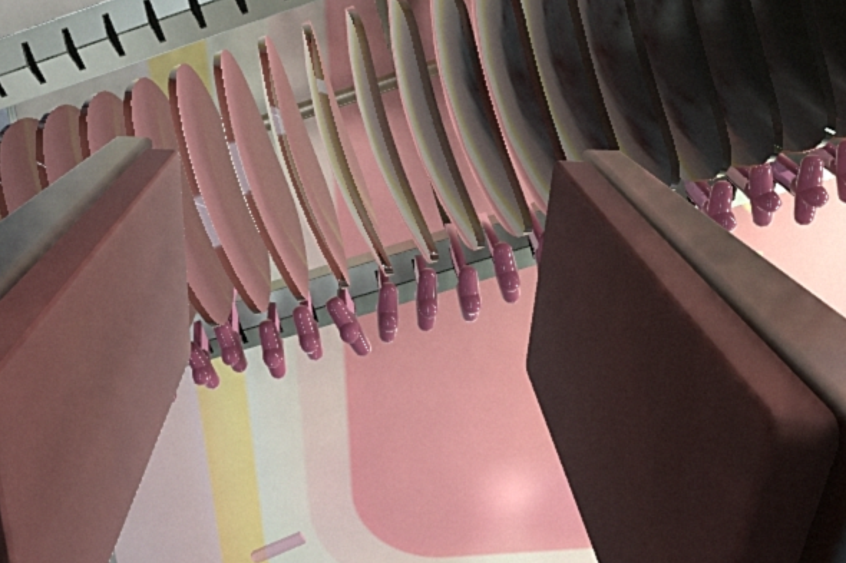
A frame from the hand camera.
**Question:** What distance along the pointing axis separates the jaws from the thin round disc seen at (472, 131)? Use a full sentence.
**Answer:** The remaining forward travel before the fingers are even with the thin round disc seen at (472, 131) is 9.1 cm.

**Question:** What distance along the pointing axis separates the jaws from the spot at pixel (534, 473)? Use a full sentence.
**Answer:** The remaining forward travel before the fingers are even with the spot at pixel (534, 473) is 18.1 cm.

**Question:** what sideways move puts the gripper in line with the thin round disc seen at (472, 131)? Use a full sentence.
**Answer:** The side-to-side move that centers the gripper on the thin round disc seen at (472, 131) is 2.4 cm right.

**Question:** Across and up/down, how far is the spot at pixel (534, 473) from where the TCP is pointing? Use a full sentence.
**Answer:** Depth aside, aligning with the spot at pixel (534, 473) needs a move of 7.4 cm right and 17.5 cm down.

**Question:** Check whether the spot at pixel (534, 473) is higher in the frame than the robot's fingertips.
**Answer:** No.

